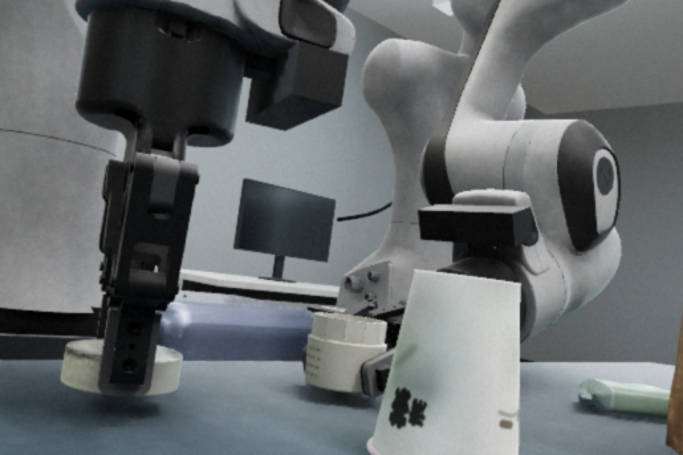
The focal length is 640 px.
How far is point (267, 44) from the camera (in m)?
0.323
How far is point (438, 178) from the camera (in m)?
0.599
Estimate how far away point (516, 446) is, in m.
0.291
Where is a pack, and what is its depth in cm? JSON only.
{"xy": [604, 398], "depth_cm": 49.0}
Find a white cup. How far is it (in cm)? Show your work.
Position in the image: (459, 320)
Edges: (390, 369), (519, 387)
Span in the image = sqrt((519 - 390)^2 + (387 - 369)^2) = 130 px
Real span: about 5.9 cm
Depth = focal length * real span / span in the image = 640 * 5.9 / 130 = 29.0 cm
